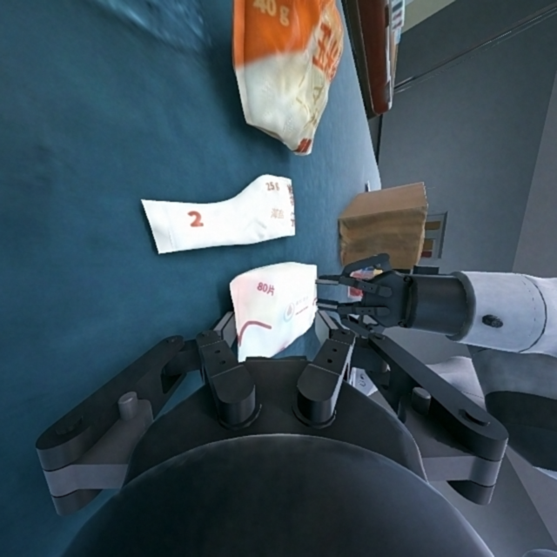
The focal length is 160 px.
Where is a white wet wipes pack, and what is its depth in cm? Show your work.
Position in the image: (274, 321)
Endpoints: (271, 264), (281, 350)
Size in pixels = √((281 − 271)² + (350 − 264)²) = 87 px
True size ≈ 9.7 cm
Distance from the camera = focal length × true size ÷ size in pixels = 160 × 9.7 ÷ 87 = 17.8 cm
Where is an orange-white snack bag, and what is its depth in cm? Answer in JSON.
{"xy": [269, 58], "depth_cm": 10.5}
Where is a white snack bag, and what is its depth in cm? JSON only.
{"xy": [271, 215], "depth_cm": 16.1}
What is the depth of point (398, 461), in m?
0.041
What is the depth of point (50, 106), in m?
0.068
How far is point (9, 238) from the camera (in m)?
0.063
